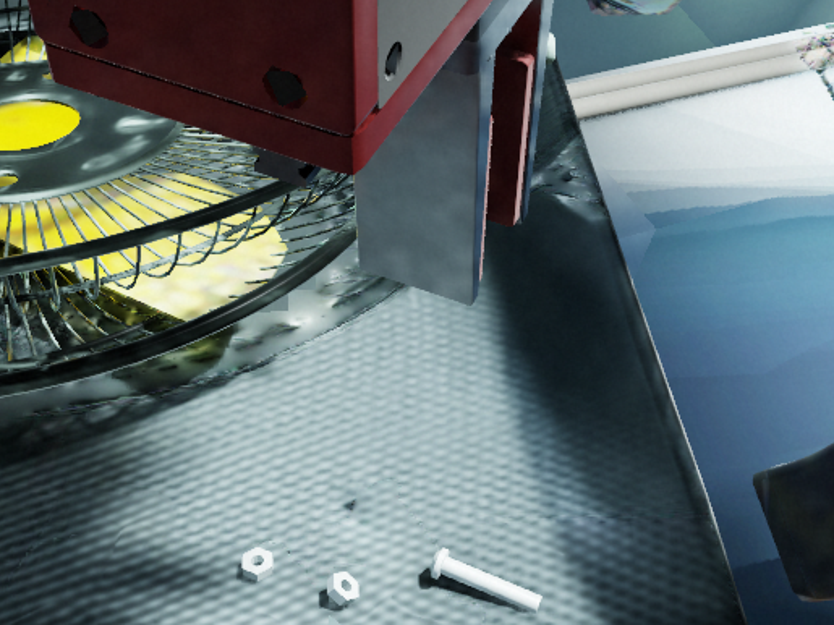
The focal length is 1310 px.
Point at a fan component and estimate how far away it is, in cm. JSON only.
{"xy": [119, 138], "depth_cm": 42.5}
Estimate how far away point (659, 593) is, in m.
0.338
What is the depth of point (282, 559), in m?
0.341
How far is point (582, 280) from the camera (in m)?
0.432
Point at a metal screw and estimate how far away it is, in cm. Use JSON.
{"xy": [444, 565], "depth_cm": 33.3}
